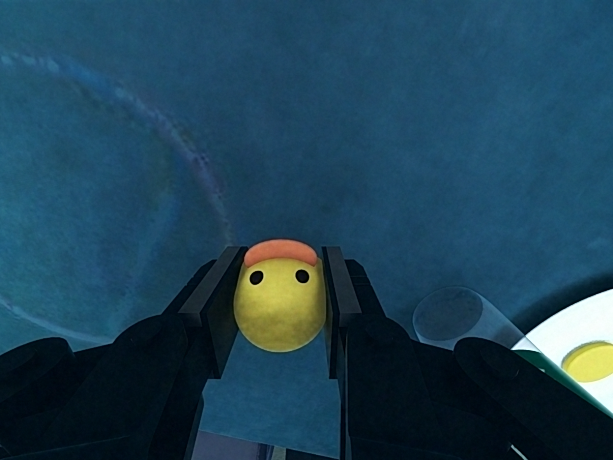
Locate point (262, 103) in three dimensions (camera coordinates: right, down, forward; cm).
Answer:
(-2.6, -7.6, 13.5)

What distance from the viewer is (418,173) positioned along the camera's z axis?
152 millimetres

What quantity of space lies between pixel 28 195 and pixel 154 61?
0.130 meters

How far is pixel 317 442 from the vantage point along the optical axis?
26.6cm

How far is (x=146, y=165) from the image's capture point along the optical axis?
14.8 centimetres

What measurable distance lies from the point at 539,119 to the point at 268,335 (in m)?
0.200

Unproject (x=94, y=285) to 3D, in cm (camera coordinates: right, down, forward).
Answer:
(-17.2, 4.5, 18.2)

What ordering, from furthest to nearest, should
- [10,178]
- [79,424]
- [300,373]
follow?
1. [300,373]
2. [10,178]
3. [79,424]

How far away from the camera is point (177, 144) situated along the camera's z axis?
0.143 m

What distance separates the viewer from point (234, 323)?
0.070m

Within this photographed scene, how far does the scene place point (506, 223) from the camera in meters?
0.166

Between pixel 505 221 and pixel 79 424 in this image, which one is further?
pixel 505 221

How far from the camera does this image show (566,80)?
13.2 cm

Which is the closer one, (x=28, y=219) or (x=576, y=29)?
(x=576, y=29)

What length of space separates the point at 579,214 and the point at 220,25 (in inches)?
10.56

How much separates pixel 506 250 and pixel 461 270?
3.5 centimetres

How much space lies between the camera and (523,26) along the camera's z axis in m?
0.123
